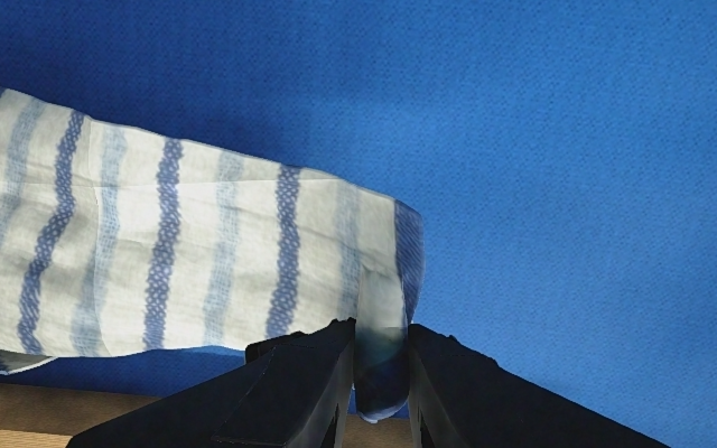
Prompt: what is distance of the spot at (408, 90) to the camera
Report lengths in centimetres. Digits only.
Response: 23.8

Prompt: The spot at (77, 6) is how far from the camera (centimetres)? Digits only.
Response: 23.8

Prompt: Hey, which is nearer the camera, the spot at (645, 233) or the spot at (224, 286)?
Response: spot at (224, 286)

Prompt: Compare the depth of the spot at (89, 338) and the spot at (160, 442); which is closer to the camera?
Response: spot at (160, 442)

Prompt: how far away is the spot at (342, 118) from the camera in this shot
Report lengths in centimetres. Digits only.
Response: 24.4

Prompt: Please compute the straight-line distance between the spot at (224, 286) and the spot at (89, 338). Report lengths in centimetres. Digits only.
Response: 3.5

